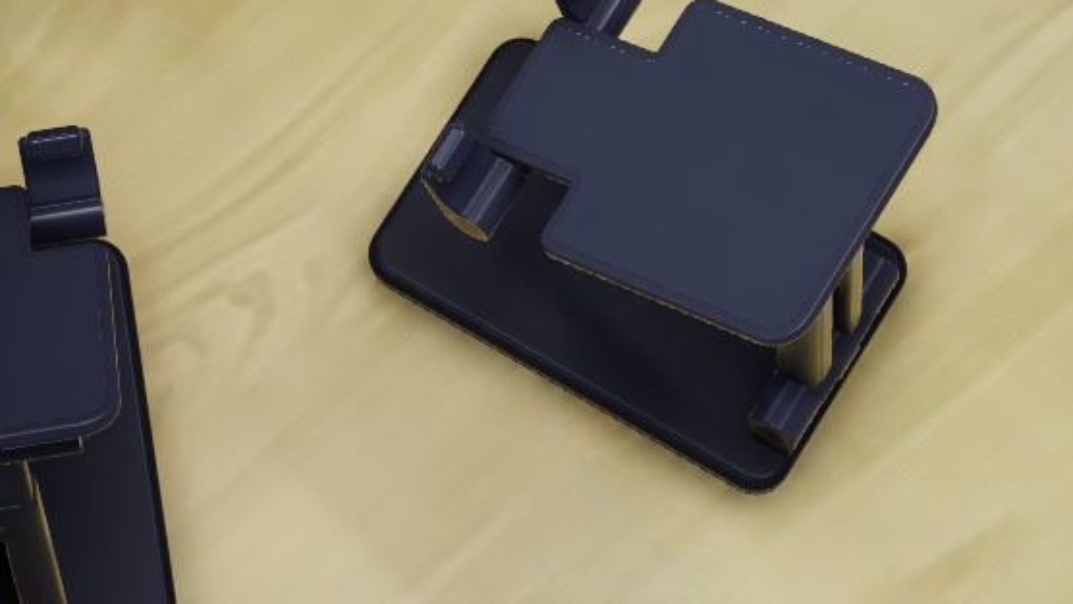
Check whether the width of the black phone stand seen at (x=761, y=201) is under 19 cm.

Yes

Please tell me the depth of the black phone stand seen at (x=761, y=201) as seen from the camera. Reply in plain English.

It's roughly 114 cm from the lens.

